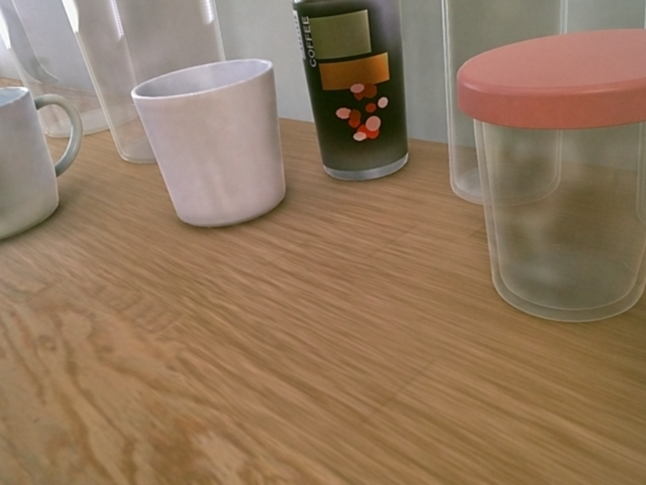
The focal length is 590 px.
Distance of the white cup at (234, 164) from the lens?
~0.329 m
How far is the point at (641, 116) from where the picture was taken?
~0.170 m
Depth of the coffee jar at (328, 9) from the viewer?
~0.329 m
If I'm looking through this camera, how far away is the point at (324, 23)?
~0.334 m
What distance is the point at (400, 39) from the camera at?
~0.354 m
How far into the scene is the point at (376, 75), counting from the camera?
~0.347 m
